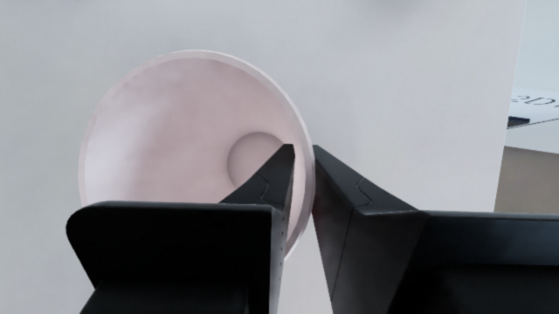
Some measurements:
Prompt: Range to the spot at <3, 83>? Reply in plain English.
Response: The spot at <3, 83> appears at a camera distance of 27.3 cm.

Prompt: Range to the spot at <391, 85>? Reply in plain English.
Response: The spot at <391, 85> appears at a camera distance of 22.5 cm.

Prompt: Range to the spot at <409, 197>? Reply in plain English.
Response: The spot at <409, 197> appears at a camera distance of 22.0 cm.

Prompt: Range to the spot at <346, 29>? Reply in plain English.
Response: The spot at <346, 29> appears at a camera distance of 23.2 cm.

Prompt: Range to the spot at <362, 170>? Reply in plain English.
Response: The spot at <362, 170> appears at a camera distance of 22.6 cm.

